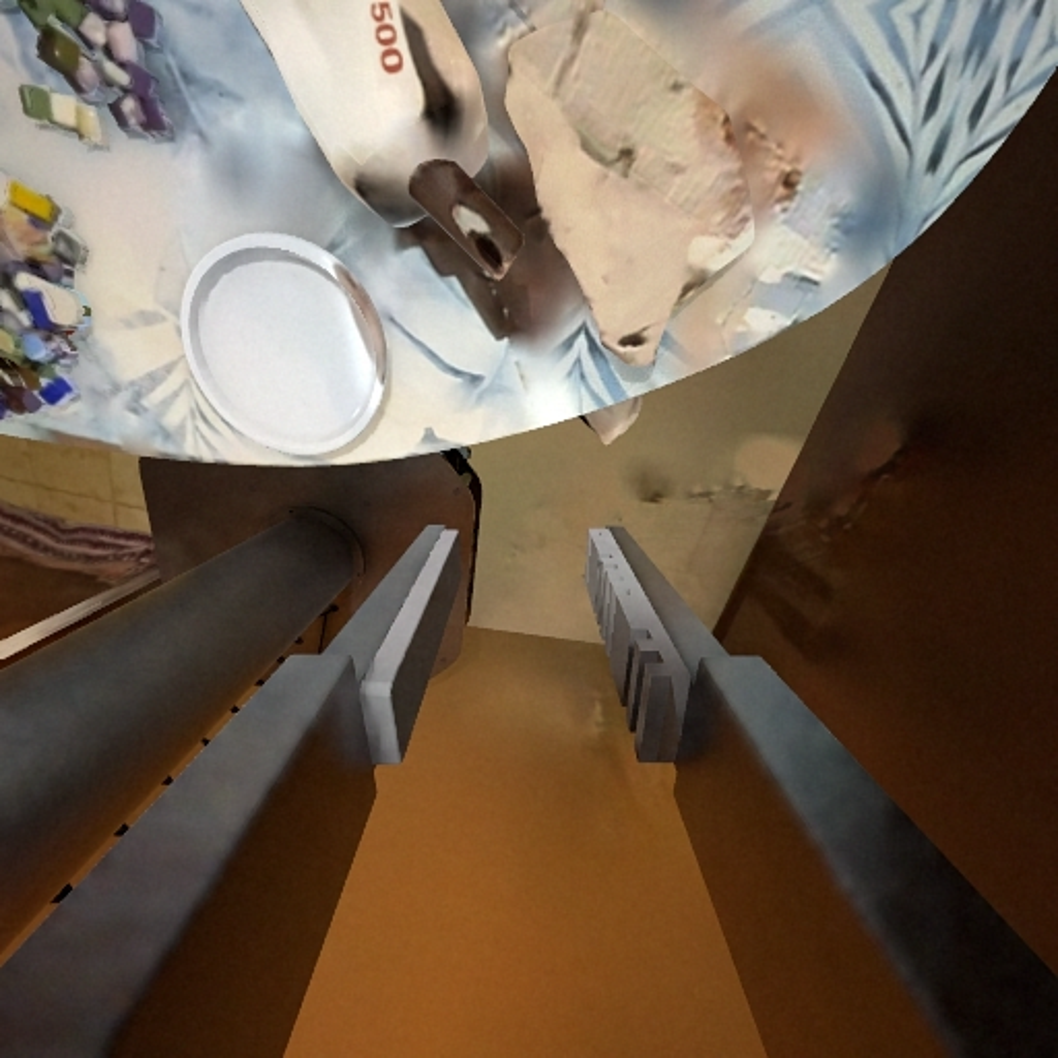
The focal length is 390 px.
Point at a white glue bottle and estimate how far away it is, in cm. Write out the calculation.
Location: (389, 145)
Edge pixels: (328, 162), (479, 82)
Span in the image = √((479 − 328)² + (162 − 82)²) = 171 px
Physical span ≈ 6.9 cm
Distance = focal length × physical span ÷ span in the image = 390 × 6.9 ÷ 171 = 15.7 cm
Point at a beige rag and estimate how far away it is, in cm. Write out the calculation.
Location: (592, 120)
Edge pixels: (541, 214), (739, 152)
Span in the image = √((739 − 541)² + (214 − 152)²) = 207 px
Physical span ≈ 10.5 cm
Distance = focal length × physical span ÷ span in the image = 390 × 10.5 ÷ 207 = 19.8 cm
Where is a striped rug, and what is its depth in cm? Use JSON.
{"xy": [27, 536], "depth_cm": 106.8}
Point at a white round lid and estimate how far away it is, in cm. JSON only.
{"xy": [327, 352], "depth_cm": 23.7}
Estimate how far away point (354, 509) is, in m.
0.688
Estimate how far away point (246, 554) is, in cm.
52.8
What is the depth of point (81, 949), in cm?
1.8
